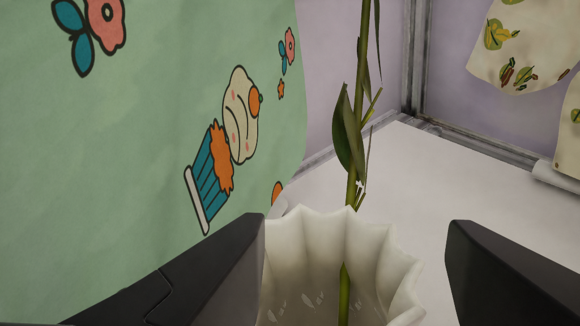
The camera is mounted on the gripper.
- Give the fingertip-relative position of the spot at pixel <578, 266>, gripper frame. I need it in mm.
= right by 236, down by 198 and forward by 309
- teleop check: sideways distance from claw to the spot at pixel <167, 73> in mm?
= left by 82
- From fingertips to the artificial flower stem at <348, 150>, what's the distance in mm?
= 79
